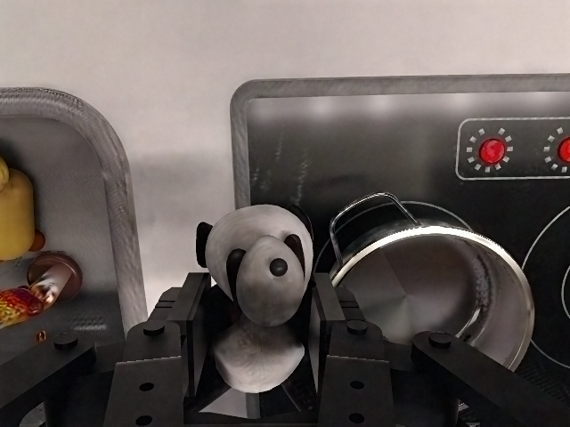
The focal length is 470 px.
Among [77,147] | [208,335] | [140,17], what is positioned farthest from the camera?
[77,147]

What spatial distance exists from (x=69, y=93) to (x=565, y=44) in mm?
226

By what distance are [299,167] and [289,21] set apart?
0.065 metres

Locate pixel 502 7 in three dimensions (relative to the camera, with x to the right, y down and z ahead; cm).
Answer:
(9.6, -9.1, 20.9)

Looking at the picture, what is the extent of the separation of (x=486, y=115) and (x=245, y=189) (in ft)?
0.385

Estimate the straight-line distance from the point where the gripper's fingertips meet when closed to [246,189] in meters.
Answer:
0.087

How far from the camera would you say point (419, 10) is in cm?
20.9

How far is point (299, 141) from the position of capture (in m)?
0.222

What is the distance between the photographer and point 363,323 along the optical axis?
0.114 m

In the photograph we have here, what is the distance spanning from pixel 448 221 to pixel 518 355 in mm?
68

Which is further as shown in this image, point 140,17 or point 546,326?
point 546,326

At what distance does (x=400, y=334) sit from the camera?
0.251 meters

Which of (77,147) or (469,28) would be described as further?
(77,147)

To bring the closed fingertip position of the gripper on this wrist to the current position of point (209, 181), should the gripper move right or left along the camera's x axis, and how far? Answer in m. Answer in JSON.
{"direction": "left", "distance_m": 0.028}

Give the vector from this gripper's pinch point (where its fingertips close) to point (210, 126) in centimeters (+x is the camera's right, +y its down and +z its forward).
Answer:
(-2.7, -7.1, 7.1)

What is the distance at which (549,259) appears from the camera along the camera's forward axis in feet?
0.786

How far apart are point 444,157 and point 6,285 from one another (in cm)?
28.2

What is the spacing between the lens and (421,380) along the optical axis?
0.346 ft

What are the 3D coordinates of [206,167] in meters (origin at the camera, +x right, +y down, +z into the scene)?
(-0.038, -0.022, 0.230)

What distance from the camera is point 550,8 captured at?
20.9 centimetres

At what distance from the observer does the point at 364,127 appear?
0.220m

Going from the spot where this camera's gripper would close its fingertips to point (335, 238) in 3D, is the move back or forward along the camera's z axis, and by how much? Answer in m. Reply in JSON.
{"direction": "forward", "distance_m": 0.052}

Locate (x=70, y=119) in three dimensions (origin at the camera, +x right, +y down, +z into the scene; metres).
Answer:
(-0.098, -0.043, 0.217)

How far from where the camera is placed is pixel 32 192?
0.284m

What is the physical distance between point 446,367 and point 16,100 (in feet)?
0.690

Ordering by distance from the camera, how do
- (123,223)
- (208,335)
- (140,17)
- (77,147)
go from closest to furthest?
1. (208,335)
2. (140,17)
3. (123,223)
4. (77,147)
